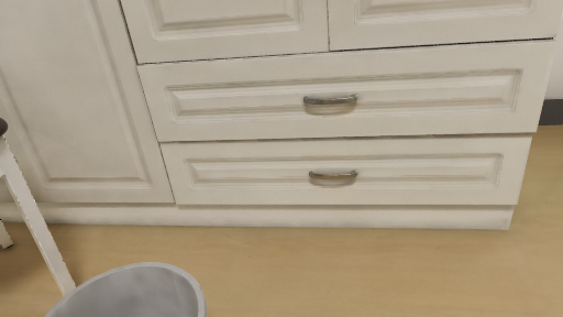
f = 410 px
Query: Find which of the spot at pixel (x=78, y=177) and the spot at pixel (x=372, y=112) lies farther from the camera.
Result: spot at pixel (x=78, y=177)
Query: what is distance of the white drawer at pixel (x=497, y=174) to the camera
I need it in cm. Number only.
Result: 87.9
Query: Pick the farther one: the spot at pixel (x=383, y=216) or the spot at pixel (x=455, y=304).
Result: spot at pixel (x=383, y=216)
